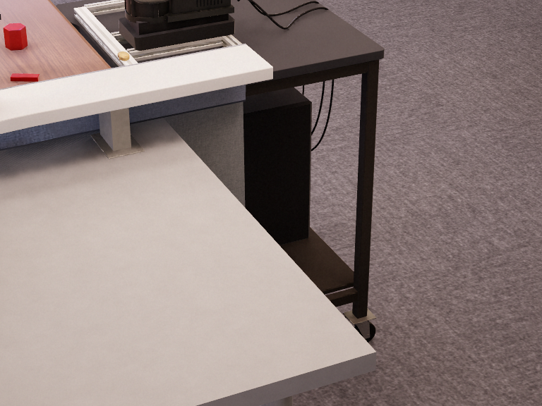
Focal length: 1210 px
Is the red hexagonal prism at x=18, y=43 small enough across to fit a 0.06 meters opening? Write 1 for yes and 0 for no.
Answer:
1
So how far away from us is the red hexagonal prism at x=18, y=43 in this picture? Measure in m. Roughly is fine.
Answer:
2.2
